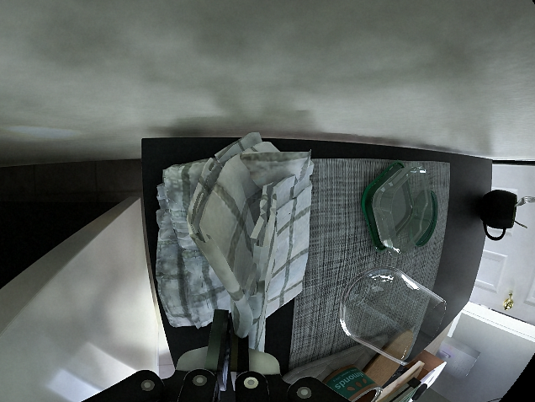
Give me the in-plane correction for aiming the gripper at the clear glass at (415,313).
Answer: Right: 0.147 m; down: 0.041 m
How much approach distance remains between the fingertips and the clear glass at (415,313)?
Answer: 0.018 m
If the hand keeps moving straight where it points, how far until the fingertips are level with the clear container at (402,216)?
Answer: 0.141 m
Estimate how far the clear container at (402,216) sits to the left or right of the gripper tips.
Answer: Right: 0.203 m
